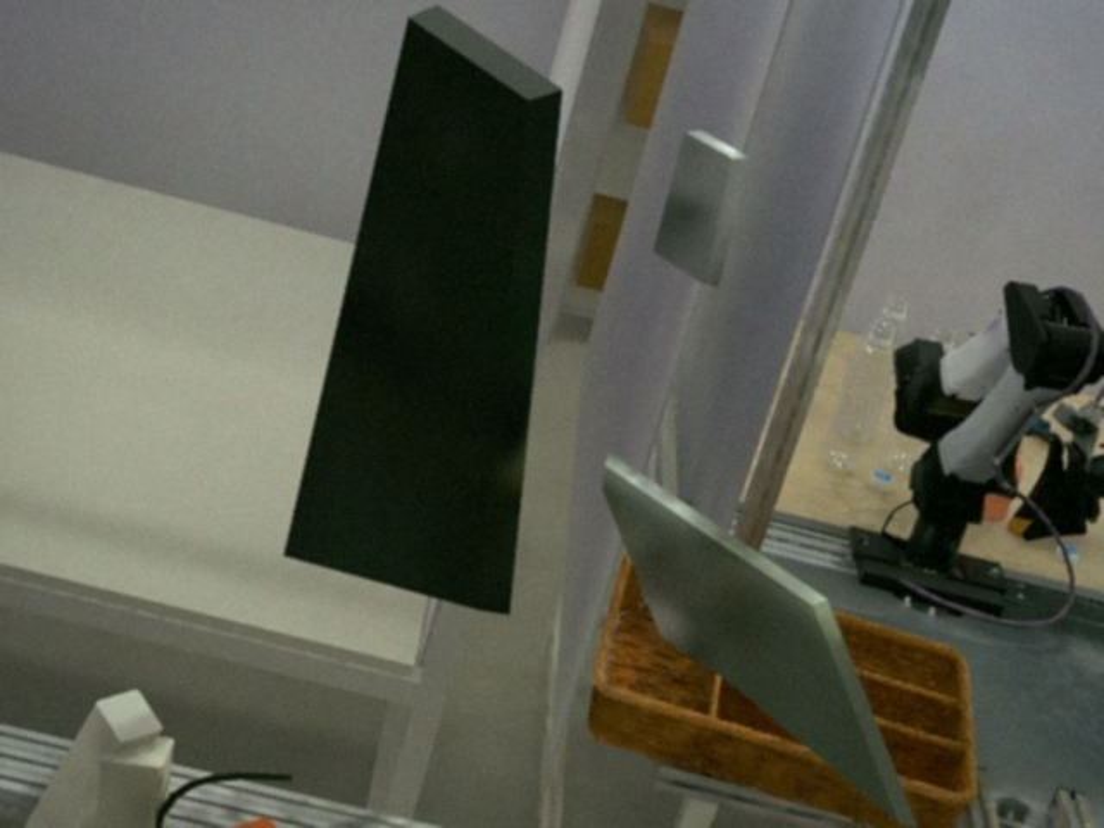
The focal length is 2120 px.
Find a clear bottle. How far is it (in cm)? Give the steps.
Position in the image: (861, 409)
Opposite edges: (831, 465), (888, 324)
Size in the image = √((888 − 831)² + (465 − 324)²) = 152 px
Real size ≈ 20.6 cm
Depth = focal length × real size ÷ size in the image = 2120 × 20.6 ÷ 152 = 287.3 cm
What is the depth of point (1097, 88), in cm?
318.4
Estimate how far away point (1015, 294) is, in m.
2.428
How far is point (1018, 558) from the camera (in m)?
2.761
